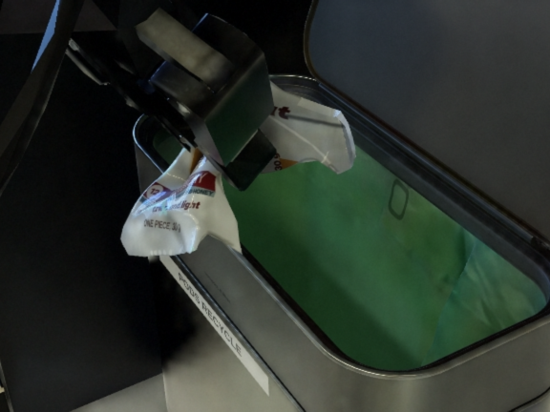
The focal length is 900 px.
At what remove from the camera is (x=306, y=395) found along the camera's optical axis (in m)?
0.374

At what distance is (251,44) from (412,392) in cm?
15.5

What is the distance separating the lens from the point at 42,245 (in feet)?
1.705

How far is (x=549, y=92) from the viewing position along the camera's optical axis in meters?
0.392

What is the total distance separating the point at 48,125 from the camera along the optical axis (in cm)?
48.2

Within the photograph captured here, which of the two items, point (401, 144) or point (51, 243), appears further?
point (51, 243)

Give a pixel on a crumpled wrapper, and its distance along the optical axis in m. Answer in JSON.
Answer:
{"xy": [181, 207], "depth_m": 0.338}

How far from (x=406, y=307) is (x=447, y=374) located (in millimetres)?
156

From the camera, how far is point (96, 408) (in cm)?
60.2

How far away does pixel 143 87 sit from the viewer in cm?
29.8

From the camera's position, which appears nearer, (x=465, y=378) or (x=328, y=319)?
(x=465, y=378)

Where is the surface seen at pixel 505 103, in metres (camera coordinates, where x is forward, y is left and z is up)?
(0.411, -0.104, 0.046)

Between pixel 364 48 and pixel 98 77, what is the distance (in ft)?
0.689

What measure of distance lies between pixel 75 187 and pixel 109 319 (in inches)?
4.14

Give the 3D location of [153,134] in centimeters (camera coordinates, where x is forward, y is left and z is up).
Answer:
(48.9, 6.6, 3.9)

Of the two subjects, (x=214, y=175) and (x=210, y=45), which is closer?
(x=210, y=45)

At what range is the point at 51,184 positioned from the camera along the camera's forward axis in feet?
1.647

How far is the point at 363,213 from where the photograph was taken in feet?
1.660
